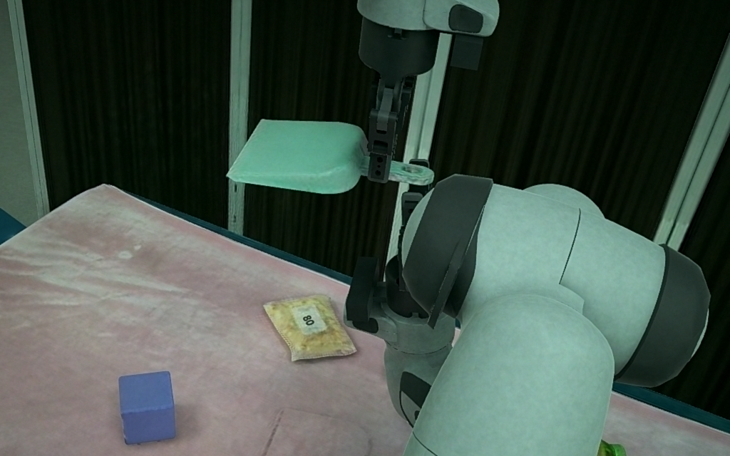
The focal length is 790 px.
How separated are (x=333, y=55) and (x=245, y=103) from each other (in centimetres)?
35.8

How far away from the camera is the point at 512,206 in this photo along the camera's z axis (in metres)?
0.544

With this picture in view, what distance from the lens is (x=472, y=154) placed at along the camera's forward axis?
5.640 feet

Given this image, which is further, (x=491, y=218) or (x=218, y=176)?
(x=218, y=176)

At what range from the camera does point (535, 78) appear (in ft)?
5.105

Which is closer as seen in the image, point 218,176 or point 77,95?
point 77,95

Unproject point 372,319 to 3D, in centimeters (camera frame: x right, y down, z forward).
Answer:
(0.9, 10.6, 92.2)

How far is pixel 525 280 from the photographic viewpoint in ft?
1.699

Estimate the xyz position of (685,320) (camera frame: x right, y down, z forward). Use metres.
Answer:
(0.209, 0.060, 0.519)

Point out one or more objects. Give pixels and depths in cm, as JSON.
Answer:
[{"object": "green dustpan", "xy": [312, 151], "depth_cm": 83.5}, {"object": "yellow food bag", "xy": [304, 326], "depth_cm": 130.1}, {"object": "blue cube", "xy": [156, 406], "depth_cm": 107.0}]

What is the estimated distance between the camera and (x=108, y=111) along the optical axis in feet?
5.823

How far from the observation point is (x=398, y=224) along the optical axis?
1.902 metres

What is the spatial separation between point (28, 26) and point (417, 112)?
80.1 centimetres

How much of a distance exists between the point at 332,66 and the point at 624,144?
0.697m

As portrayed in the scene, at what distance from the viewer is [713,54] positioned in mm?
1341

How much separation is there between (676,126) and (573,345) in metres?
1.098

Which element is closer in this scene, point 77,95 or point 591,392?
point 591,392

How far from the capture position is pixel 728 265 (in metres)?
1.457
